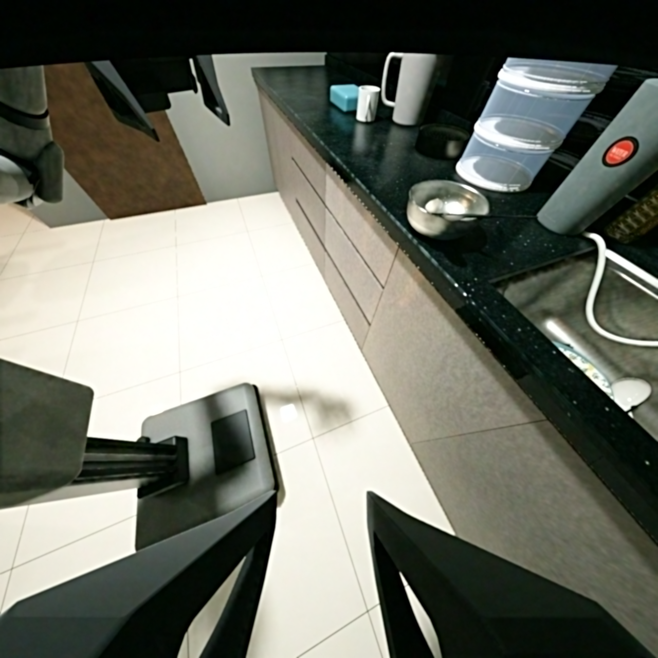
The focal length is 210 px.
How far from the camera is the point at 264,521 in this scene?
0.075 metres

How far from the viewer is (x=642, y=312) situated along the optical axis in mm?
514

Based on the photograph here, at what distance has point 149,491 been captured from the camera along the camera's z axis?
2.308 feet

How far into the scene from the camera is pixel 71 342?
4.241 feet

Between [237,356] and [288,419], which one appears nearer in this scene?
[288,419]

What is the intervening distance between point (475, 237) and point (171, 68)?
2.115 feet

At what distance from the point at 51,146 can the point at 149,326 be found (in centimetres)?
124.9

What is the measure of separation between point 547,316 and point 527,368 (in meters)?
0.496

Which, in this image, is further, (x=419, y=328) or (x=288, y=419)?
(x=288, y=419)

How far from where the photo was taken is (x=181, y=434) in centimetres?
87.0

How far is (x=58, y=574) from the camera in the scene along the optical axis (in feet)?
2.598

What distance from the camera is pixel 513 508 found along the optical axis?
511 mm

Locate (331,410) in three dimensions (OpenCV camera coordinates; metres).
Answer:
(0.015, 0.436, 1.128)

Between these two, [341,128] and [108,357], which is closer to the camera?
[341,128]

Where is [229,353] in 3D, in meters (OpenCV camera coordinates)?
(-0.609, 0.152, 1.283)

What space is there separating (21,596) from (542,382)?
1.756 m

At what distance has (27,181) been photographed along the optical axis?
1.191ft
